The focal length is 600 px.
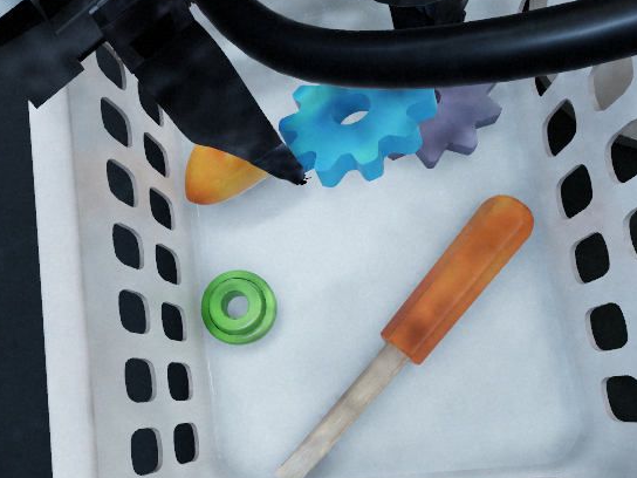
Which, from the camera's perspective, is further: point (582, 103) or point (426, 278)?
point (426, 278)

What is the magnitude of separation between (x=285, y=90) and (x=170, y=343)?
5.44 inches

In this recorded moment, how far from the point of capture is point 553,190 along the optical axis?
0.855 feet

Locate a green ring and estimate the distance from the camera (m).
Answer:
[248, 285], 0.265 m

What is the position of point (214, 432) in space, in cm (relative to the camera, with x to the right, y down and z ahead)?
(-4.6, 8.7, 25.9)

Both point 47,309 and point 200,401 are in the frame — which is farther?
point 200,401

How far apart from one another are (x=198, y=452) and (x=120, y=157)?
125 millimetres

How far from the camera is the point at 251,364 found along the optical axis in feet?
0.883

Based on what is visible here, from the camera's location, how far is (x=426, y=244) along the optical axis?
279mm

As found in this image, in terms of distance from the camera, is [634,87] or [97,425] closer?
[97,425]

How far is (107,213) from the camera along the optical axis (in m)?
0.203

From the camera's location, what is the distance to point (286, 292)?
0.908 feet

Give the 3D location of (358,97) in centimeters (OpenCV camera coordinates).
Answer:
(1.1, -4.6, 21.6)

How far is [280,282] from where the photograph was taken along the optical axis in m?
0.278

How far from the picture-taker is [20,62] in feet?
0.426

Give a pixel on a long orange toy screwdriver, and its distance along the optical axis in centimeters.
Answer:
(417,330), 25.1 centimeters

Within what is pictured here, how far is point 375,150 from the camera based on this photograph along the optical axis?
0.648 ft

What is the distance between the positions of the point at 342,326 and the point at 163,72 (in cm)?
16.0
